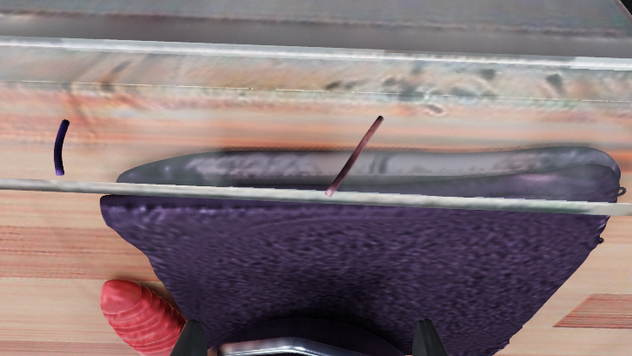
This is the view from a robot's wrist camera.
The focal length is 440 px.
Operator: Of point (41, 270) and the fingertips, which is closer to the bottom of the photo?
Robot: the fingertips
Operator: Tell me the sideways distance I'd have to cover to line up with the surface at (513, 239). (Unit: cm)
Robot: right: 4.8 centimeters
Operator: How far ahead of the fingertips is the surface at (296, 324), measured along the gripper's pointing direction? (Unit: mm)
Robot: 22 millimeters
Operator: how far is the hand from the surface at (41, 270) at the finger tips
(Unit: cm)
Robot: 9.6 centimeters
